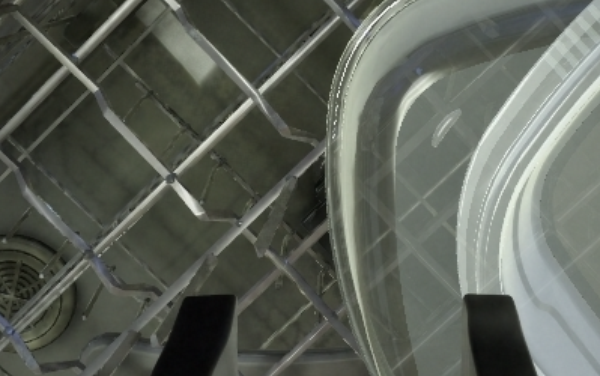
Prompt: From the camera, how far is the spot at (134, 17)?
Response: 76.0 cm.

Prompt: I need to know which of the spot at (20, 98) and the spot at (496, 367) is farther from the camera.
Response: The spot at (20, 98).

Prompt: Say the depth of the spot at (262, 336).
Response: 80.7 cm.

Prompt: Find the depth of the spot at (107, 306).
Response: 80.7 cm.

Prompt: distance the spot at (134, 17) and the spot at (107, 306)
Response: 20.0 cm.

